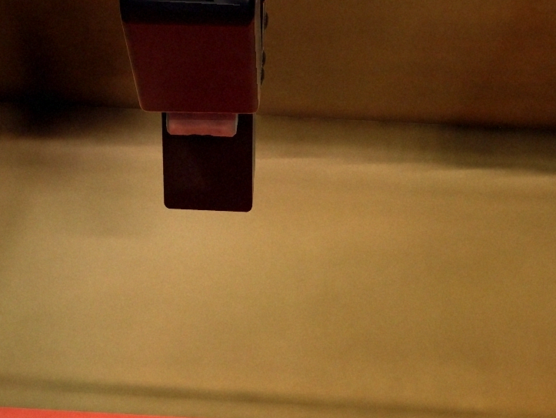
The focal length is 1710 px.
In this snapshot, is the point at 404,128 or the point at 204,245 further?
the point at 404,128

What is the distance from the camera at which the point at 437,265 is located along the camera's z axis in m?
0.572

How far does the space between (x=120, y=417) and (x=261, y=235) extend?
0.346 feet

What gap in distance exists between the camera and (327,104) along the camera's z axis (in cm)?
62.7

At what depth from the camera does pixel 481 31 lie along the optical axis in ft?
1.970

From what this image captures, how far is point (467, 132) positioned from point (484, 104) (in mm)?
12

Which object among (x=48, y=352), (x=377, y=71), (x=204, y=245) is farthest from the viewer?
(x=377, y=71)

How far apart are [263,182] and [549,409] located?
13.8 centimetres

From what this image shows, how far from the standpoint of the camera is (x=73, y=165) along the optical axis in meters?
0.608

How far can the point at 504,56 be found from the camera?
1.991 feet

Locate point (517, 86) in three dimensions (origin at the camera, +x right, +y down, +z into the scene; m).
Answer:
(0.086, -0.044, 0.616)

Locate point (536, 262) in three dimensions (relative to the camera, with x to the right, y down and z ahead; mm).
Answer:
(86, 18, 574)

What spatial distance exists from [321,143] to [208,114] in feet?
0.738

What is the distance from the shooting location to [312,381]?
0.531 meters

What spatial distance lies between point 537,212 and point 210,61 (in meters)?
0.263

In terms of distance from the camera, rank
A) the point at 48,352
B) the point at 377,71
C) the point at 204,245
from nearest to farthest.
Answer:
the point at 48,352
the point at 204,245
the point at 377,71

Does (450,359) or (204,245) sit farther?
(204,245)

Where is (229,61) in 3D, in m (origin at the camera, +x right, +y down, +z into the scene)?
(-0.010, -0.030, 0.353)

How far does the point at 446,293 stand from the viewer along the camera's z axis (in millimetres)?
562

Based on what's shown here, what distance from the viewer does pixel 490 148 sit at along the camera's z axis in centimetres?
61.9

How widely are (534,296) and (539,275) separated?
0.011m

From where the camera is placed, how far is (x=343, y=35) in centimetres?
60.6

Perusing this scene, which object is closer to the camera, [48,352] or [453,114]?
[48,352]
